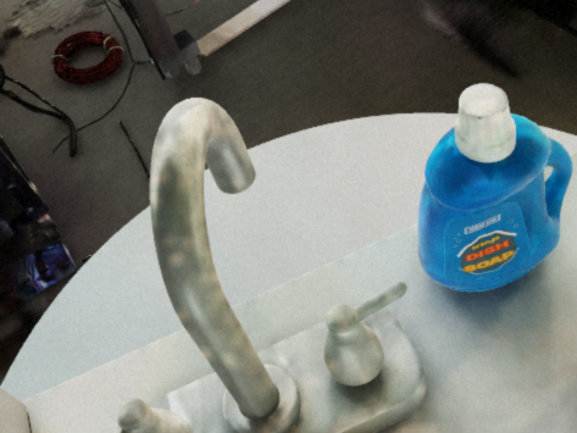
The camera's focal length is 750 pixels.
Input: I'm trying to tell which is farther from the camera, the spot at [329, 265] or the blue bottle @ [467, 212].
Output: the spot at [329, 265]
Input: How far away from the viewer does the spot at [497, 365] sit?
Output: 366mm
Input: i need the depth for the spot at [200, 264]
Output: 267mm
Input: What distance is the spot at [173, 148] from the camera at?
Output: 268mm
